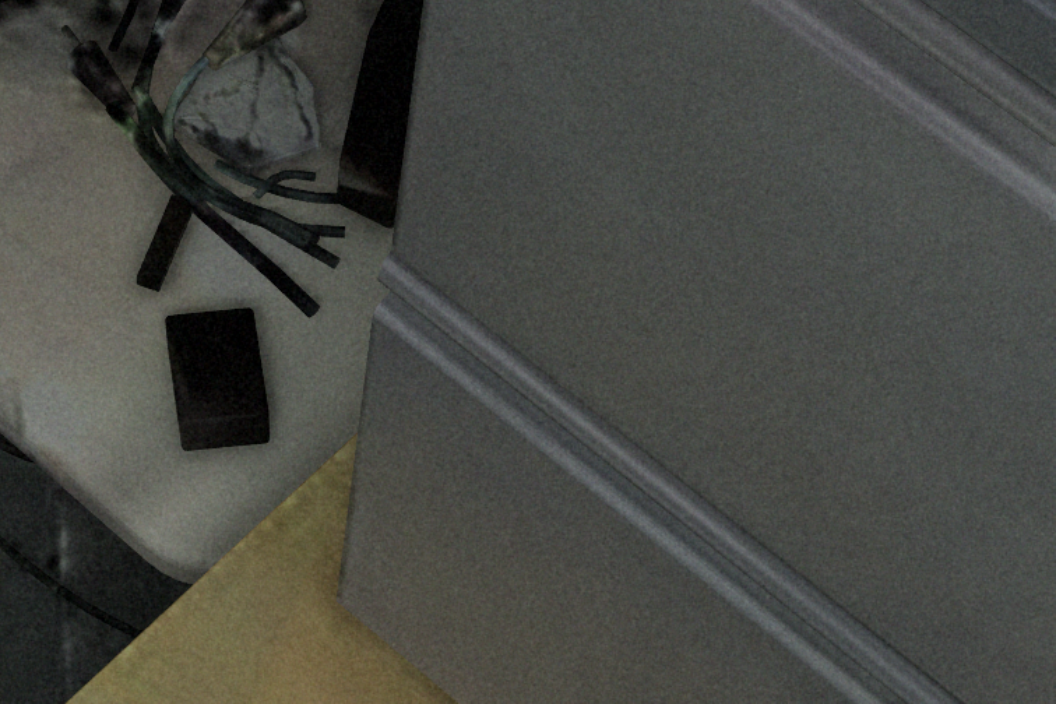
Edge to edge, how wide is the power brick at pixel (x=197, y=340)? ~0.04 meters
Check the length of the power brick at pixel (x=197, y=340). ~0.07 meters
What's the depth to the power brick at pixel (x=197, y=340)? ~1.61 meters
